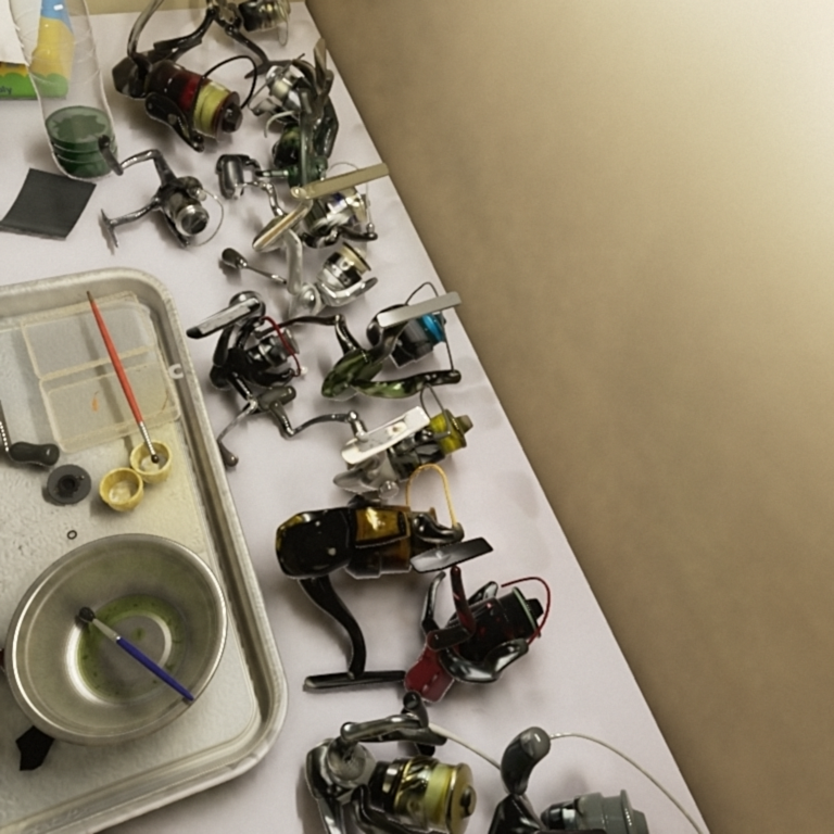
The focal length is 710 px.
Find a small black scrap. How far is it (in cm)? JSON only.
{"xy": [33, 742], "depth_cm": 45.3}
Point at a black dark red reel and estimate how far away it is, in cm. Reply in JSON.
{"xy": [472, 636], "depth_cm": 49.3}
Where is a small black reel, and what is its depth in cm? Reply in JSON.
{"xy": [237, 373], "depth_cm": 58.8}
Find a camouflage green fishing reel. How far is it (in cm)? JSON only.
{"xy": [414, 341], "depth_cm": 60.8}
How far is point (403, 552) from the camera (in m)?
0.500
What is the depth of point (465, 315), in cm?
68.2
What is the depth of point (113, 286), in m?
0.630
